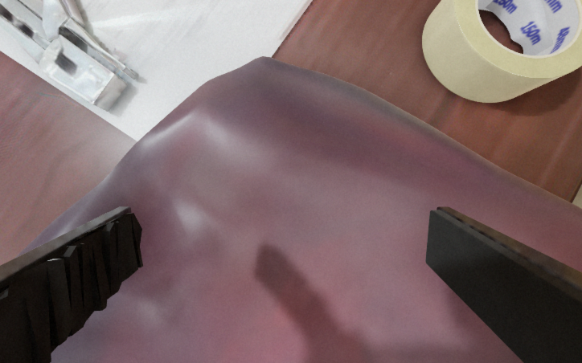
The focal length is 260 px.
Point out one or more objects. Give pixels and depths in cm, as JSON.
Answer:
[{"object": "tape roll", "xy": [567, 14], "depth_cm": 19.8}, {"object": "silver stapler", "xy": [44, 35], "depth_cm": 20.6}]

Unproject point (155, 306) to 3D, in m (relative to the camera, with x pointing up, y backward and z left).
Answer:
(-0.065, -0.143, 0.072)

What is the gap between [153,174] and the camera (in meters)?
0.153

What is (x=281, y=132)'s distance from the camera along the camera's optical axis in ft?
0.508

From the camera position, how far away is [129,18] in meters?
0.226

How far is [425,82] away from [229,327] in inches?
9.64

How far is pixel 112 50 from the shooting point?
223mm

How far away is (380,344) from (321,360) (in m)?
0.033

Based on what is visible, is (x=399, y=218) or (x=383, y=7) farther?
(x=383, y=7)

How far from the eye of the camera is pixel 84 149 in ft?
0.718

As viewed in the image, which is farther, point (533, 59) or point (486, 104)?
point (486, 104)

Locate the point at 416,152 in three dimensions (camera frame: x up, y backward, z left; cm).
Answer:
(1.9, -16.5, -7.8)

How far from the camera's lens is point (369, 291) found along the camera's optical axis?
0.156m

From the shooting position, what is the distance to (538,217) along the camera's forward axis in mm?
162

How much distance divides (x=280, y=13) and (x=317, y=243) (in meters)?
0.209

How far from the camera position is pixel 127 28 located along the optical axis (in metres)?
0.225

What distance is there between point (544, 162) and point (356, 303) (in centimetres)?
21.3

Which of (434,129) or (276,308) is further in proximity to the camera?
(434,129)
